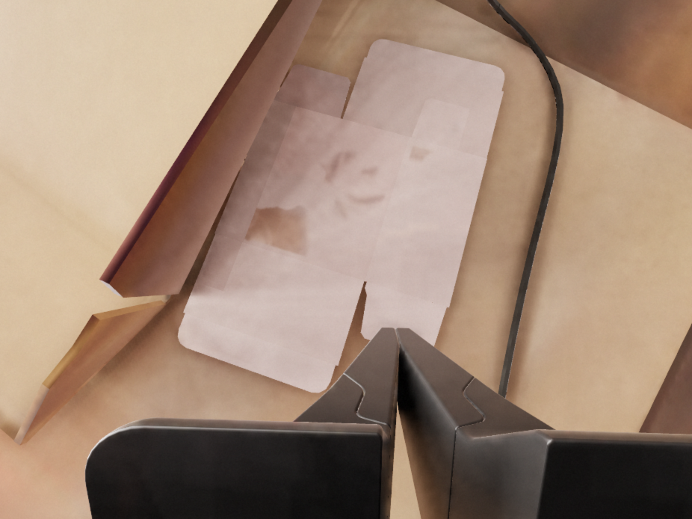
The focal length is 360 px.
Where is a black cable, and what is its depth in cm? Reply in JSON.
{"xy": [542, 206], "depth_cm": 18.5}
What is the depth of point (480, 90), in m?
0.20
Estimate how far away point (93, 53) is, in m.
0.18
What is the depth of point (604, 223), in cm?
18.8
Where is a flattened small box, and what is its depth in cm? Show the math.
Pixel: (354, 217)
Opposite edges: (289, 384), (410, 45)
Size in pixels = sqrt((410 - 289)^2 + (384 - 45)^2) = 360 px
Actual size ≈ 19.5 cm
Distance from the camera = focal length * actual size / size in pixels = 360 * 19.5 / 360 = 19.5 cm
